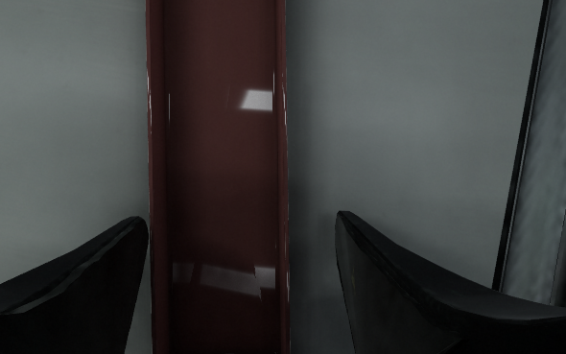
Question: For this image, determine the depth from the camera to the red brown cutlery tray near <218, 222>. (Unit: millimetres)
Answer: Somewhere near 162 mm.

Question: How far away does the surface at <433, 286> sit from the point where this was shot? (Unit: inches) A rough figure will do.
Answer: Around 3 in.

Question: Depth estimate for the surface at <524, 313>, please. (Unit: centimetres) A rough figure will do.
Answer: The surface at <524, 313> sits about 6 cm away.

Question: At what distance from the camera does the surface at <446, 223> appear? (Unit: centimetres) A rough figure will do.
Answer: I'd say 17 cm.

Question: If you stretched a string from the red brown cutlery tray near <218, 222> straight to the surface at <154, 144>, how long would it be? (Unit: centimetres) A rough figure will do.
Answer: That's roughly 4 cm.

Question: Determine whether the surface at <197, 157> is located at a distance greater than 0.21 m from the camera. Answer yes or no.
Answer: no

